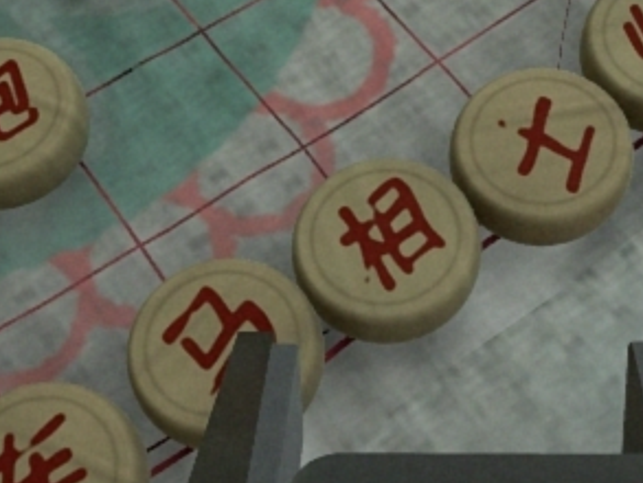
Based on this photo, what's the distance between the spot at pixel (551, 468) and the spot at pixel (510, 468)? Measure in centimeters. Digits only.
0.2
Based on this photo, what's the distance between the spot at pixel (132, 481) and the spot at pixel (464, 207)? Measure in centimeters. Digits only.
6.2
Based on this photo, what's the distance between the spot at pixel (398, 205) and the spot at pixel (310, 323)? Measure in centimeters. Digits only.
2.3
